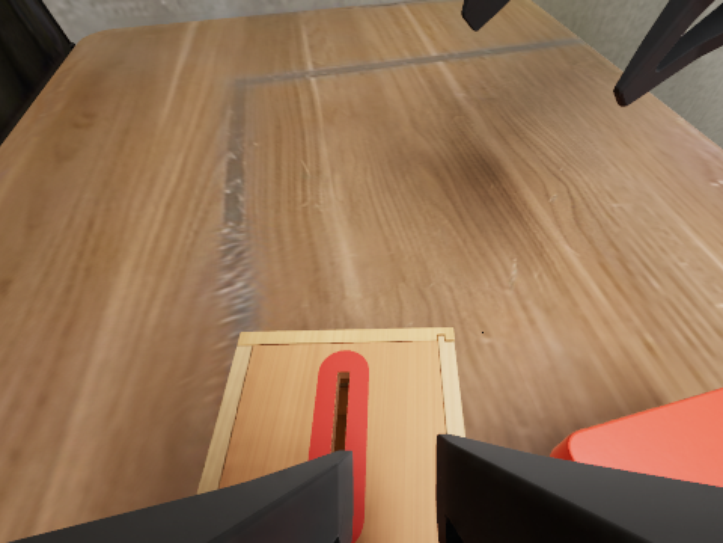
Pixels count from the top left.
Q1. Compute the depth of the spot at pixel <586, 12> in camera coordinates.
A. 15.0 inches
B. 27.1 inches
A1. B. 27.1 inches

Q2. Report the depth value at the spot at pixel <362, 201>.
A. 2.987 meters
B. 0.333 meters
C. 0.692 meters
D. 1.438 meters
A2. B. 0.333 meters

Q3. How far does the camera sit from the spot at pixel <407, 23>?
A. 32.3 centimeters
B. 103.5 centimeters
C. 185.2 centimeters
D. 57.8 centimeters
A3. D. 57.8 centimeters

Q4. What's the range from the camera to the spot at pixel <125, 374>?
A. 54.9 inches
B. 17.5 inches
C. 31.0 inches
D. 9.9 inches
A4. D. 9.9 inches

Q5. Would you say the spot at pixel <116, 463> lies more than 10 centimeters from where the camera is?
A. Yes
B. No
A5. A. Yes

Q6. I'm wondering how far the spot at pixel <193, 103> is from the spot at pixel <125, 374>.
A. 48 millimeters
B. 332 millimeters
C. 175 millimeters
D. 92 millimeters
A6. B. 332 millimeters

